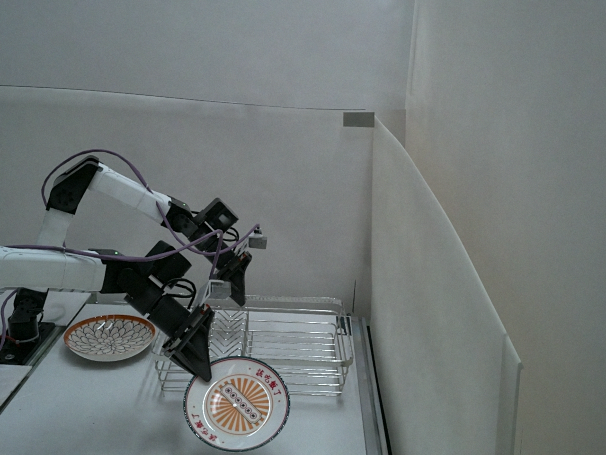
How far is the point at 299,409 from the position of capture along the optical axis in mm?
1380

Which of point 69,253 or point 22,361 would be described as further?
point 22,361

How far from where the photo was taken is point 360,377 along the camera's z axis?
5.093 feet

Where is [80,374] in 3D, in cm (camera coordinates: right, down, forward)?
(-47.9, 31.7, 146.9)

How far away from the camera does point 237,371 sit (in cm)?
120.5

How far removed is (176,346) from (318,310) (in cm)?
54.2

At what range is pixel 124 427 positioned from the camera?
1294 mm

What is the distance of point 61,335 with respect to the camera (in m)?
1.676

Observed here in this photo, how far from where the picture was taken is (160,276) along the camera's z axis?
1.178 meters

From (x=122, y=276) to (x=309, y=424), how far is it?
0.485 metres

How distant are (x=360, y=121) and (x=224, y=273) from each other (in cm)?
49.9

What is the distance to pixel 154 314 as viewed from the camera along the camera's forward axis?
1.170 metres

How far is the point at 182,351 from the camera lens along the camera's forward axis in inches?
46.27

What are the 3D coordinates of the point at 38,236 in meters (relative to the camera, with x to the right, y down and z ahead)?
(-0.581, 0.019, 1.499)

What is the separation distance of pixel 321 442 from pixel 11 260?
643 millimetres

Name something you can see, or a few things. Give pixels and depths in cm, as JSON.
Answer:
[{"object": "silver wire dish rack", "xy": [270, 361], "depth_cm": 133.8}, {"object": "patterned plate", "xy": [230, 413], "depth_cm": 115.1}]

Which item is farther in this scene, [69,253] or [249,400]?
[249,400]

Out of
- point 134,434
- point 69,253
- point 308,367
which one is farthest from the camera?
point 308,367
